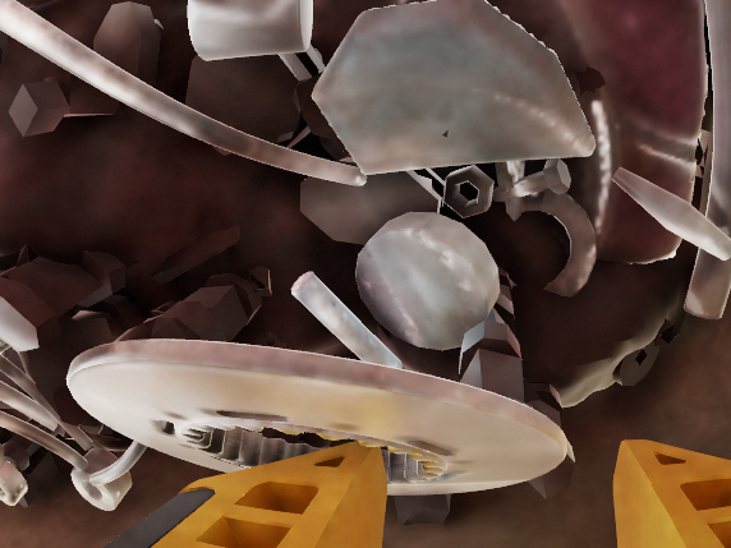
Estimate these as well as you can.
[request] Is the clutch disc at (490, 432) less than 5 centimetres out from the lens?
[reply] no
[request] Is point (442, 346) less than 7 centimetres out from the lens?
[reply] no
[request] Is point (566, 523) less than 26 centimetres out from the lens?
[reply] yes
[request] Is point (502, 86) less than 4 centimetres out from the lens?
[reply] no
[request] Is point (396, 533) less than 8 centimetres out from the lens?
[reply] no
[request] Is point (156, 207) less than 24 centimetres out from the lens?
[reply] yes
